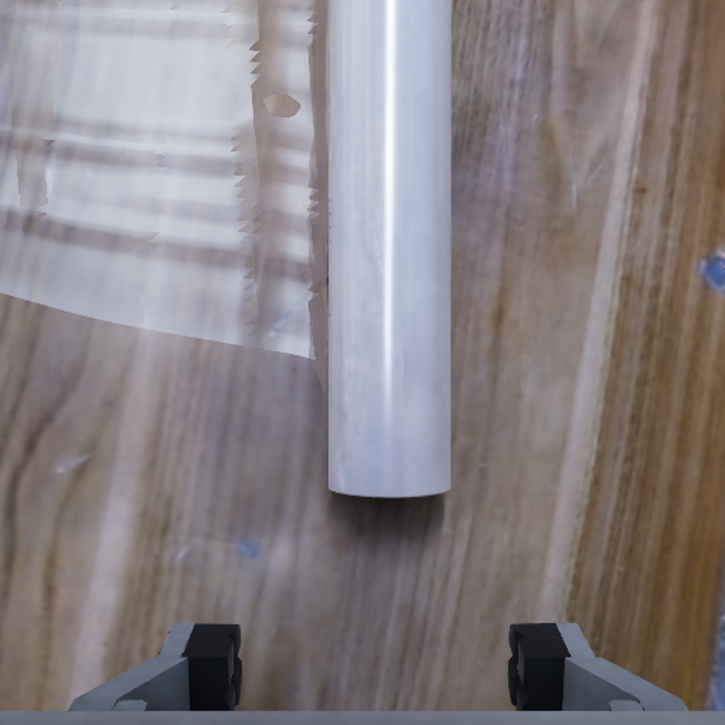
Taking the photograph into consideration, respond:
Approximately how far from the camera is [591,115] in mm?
341

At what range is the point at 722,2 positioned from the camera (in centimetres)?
34.8

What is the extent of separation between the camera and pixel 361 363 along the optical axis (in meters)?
0.287

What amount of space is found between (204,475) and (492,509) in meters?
0.115

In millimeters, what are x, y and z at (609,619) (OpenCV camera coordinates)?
(101, 105, 341)

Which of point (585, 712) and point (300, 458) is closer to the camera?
point (585, 712)

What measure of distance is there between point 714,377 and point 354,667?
0.189 metres

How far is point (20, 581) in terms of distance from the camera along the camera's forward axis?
12.25 inches

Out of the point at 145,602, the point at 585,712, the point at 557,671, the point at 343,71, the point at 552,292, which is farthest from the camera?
the point at 552,292

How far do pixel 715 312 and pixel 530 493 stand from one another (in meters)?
0.109

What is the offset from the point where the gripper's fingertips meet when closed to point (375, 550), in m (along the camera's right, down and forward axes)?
(0.002, 0.009, 0.140)

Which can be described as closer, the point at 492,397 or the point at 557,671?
the point at 557,671

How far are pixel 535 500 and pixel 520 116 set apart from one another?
155 millimetres

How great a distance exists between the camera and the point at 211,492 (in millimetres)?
320

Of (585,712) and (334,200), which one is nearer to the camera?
(585,712)

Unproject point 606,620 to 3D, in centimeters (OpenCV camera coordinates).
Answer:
(10.0, 10.6, 34.1)

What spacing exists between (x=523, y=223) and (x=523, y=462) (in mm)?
97

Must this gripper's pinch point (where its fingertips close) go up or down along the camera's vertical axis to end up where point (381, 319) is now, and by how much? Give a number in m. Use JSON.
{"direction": "up", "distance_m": 0.080}

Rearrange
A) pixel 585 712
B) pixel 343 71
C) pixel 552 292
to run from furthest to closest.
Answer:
pixel 552 292 > pixel 343 71 > pixel 585 712

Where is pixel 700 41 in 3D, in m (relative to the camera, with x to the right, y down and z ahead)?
(0.140, -0.133, 0.347)

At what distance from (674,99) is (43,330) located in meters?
0.269

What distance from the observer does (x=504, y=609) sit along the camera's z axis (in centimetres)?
33.6

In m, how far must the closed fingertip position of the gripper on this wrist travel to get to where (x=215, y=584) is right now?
0.145

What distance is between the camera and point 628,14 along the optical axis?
0.343 m

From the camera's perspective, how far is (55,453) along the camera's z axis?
0.313 meters

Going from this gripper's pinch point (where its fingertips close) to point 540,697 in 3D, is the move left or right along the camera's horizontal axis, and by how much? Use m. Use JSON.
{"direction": "right", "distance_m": 0.034}

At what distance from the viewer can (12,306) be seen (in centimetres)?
31.1
